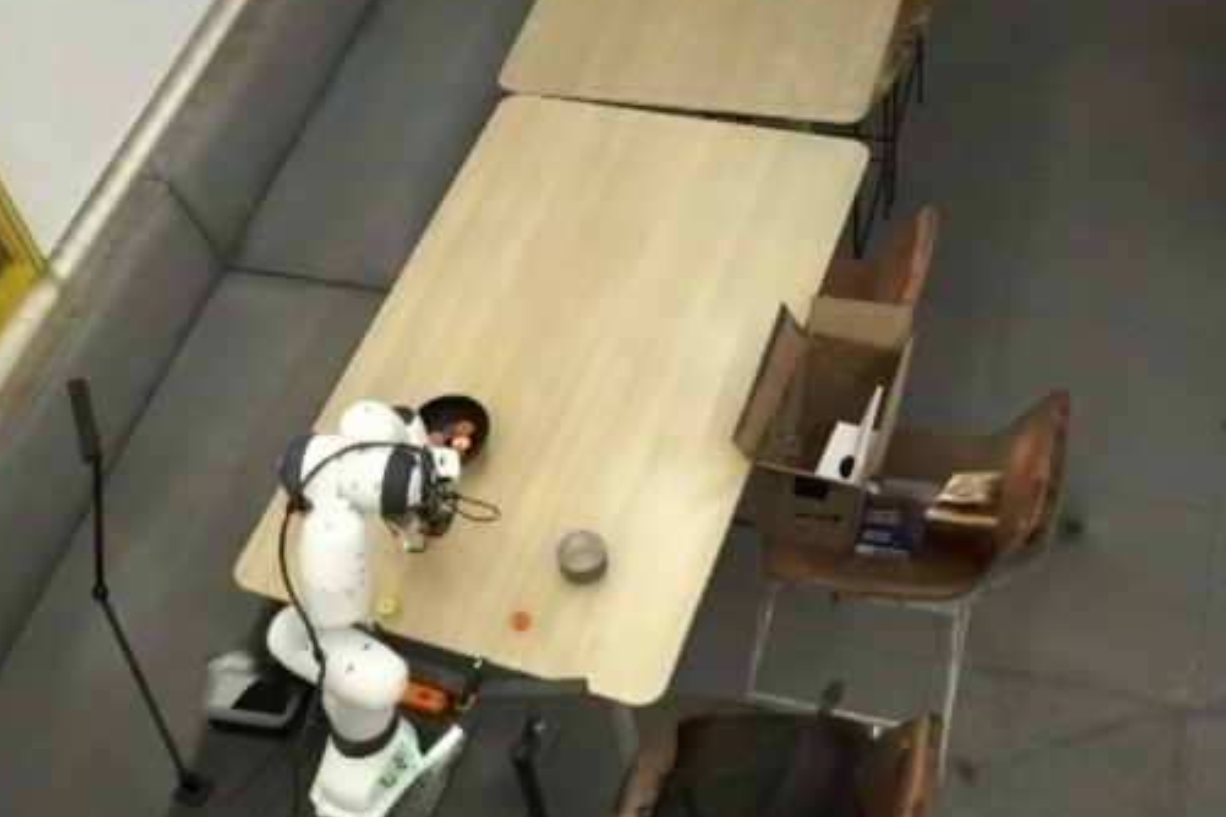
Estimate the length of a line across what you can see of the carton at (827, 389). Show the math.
Real size: about 50.7 cm
Endpoints: (778, 538), (857, 301)
Size in pixels = sqrt((857 - 778)^2 + (538 - 301)^2) = 250 px
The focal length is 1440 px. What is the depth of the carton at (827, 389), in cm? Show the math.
Depth = focal length * real size / size in pixels = 1440 * 50.7 / 250 = 292.0 cm
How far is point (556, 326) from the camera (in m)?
3.127
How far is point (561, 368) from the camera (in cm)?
306.1
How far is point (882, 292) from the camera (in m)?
3.266
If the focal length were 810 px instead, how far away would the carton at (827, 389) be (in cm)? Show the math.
Depth = focal length * real size / size in pixels = 810 * 50.7 / 250 = 164.3 cm
